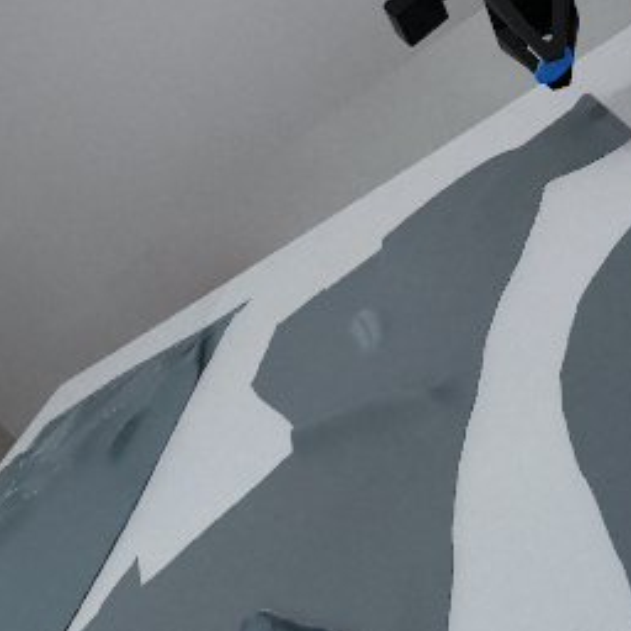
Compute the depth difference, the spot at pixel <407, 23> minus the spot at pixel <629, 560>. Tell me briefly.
Around 25.1 centimeters, I think.
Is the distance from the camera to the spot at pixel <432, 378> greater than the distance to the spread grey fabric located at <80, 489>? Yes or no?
No.
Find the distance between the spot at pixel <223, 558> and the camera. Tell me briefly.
58.1 centimeters or so.
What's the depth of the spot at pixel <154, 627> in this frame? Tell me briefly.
Close to 56.7 centimeters.
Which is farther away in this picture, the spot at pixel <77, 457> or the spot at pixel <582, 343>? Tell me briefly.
The spot at pixel <77, 457>.
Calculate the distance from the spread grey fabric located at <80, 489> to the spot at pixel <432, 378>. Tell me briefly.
Somewhere around 50.3 centimeters.
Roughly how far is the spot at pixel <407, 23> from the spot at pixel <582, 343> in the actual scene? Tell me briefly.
I get 28.0 centimeters.
